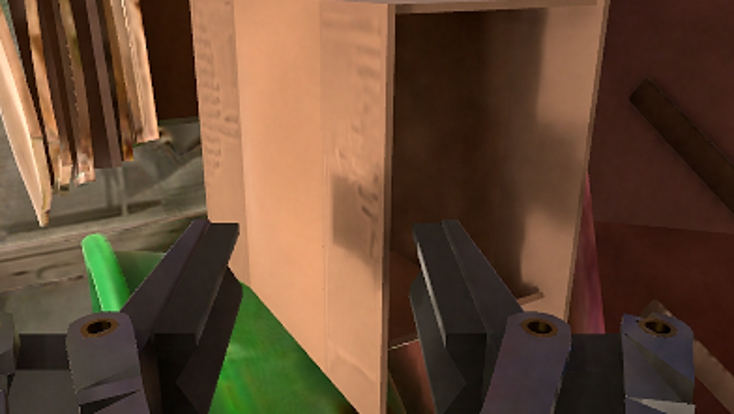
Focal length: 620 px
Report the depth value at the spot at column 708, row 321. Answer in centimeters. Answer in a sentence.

The distance from the camera to the spot at column 708, row 321 is 67.8 centimeters.

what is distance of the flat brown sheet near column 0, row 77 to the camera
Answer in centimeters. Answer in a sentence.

Relative to the camera, the flat brown sheet near column 0, row 77 sits at a depth of 38.7 centimeters.

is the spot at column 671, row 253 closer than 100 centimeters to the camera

yes

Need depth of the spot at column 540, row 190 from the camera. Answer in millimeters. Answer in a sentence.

Along the camera's viewing axis, the spot at column 540, row 190 is 230 millimeters out.

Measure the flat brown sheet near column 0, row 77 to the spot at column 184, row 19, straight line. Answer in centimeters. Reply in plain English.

Straight-line distance, the flat brown sheet near column 0, row 77 to the spot at column 184, row 19: 12.2 centimeters.

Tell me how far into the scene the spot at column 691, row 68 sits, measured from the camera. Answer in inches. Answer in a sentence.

The spot at column 691, row 68 appears at a camera distance of 22.0 inches.

